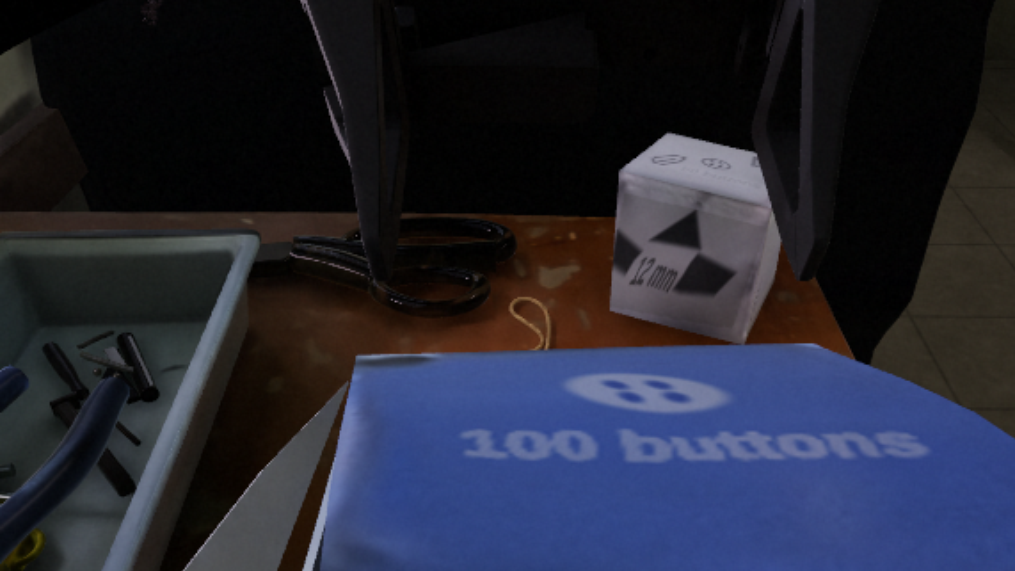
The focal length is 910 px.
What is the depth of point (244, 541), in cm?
10.1
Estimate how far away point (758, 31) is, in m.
0.247
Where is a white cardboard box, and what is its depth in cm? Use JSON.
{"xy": [681, 244], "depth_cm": 42.5}
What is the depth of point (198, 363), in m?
0.348
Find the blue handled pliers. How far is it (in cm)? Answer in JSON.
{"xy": [73, 452], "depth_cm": 32.1}
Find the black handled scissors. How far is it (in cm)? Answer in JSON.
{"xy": [423, 264], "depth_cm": 47.7}
